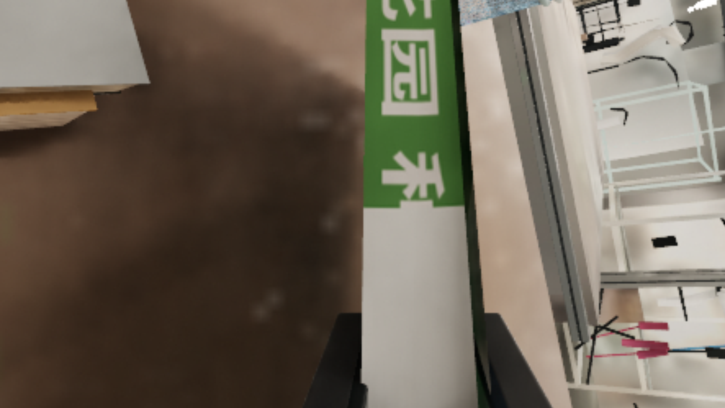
Input: How far in front of the end effector tip, along its axis, is point (262, 253) (cm)?
Output: 9.1 centimetres in the pointing direction.
Input: Quick one: lateral offset from the jaws to point (262, 253) (cm)?
Output: 5.8 centimetres left, approximately.
Input: Point (301, 358) sits on which side of the fingers, left or right?
Output: For point (301, 358), it's left.
Input: Please report the distance between the lens and point (301, 358). I need it in cm.
Output: Roughly 17.2 centimetres.
